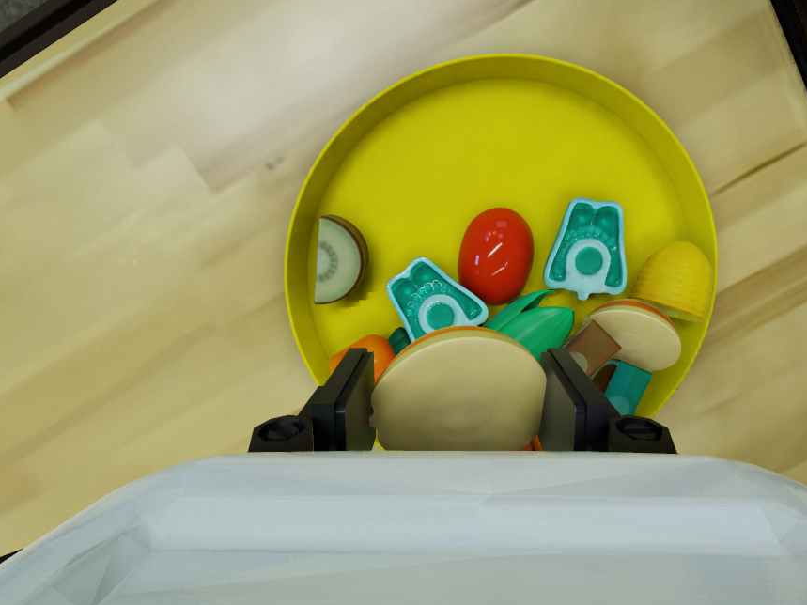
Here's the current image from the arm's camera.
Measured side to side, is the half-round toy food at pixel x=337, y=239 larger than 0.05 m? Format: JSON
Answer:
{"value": false}
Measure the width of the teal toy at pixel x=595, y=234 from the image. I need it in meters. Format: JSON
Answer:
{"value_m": 0.043}
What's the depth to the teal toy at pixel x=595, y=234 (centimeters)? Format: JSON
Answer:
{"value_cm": 24.3}
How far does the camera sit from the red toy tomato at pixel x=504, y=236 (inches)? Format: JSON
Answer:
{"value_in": 9.3}
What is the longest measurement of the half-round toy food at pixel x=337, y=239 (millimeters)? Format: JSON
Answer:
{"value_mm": 47}
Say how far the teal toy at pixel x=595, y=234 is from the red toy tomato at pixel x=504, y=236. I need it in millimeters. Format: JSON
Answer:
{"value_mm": 53}
